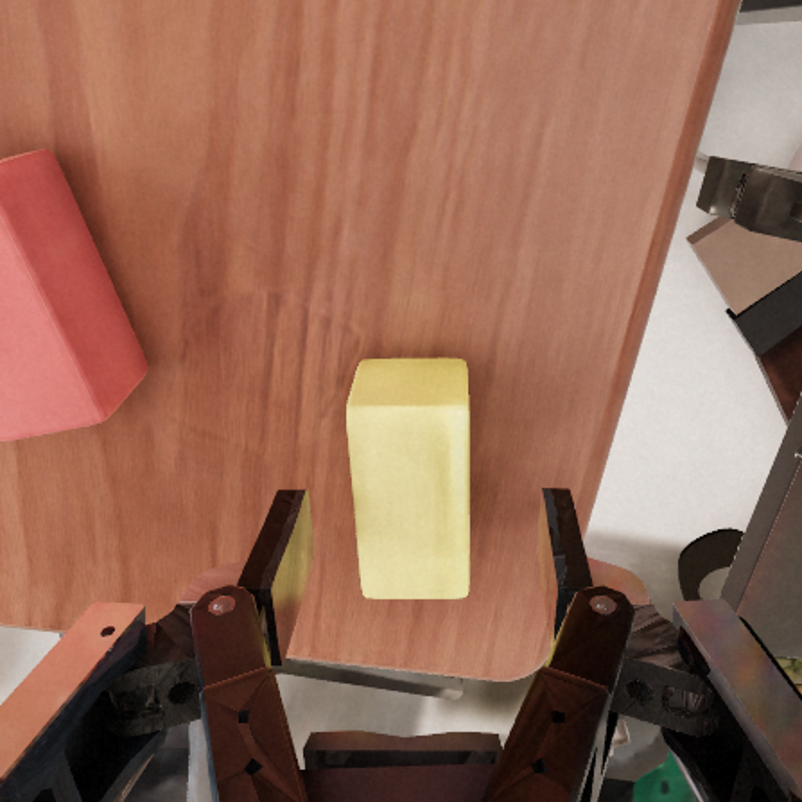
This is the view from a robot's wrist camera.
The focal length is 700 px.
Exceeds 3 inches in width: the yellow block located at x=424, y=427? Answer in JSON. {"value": false}
